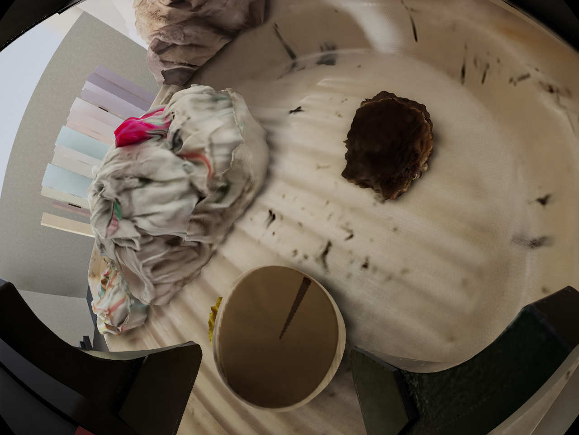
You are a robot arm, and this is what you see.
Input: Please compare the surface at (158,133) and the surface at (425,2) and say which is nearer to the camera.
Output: surface at (425,2)
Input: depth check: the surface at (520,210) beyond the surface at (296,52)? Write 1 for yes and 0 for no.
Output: 0
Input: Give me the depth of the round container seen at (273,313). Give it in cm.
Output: 12.7
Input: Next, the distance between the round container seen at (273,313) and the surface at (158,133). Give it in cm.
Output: 19.6
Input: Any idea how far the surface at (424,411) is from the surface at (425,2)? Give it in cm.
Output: 26.1
